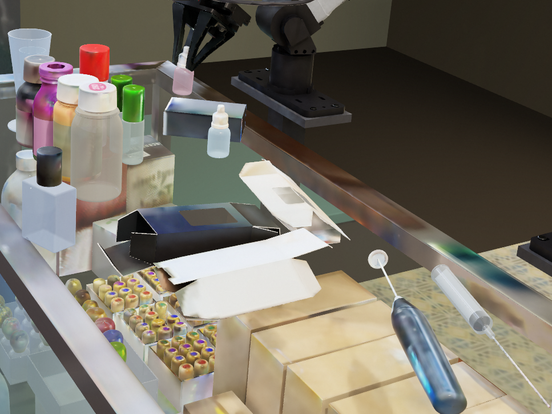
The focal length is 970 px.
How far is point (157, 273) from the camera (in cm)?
88.1
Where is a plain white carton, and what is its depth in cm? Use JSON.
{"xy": [281, 278], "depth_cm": 89.6}
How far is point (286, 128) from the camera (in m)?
1.44
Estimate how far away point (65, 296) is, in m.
0.86
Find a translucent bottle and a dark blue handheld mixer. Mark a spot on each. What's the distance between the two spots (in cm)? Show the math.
Translucent bottle: pixel (91, 152), depth: about 102.7 cm
Dark blue handheld mixer: pixel (435, 373), depth: about 76.0 cm
Offset in the image plane: about 36.4 cm
Depth offset = 102.7 - 76.0 = 26.7 cm
Straight-line distance = sqrt(offset in the image plane^2 + depth offset^2) = sqrt(36.4^2 + 26.7^2) = 45.1 cm
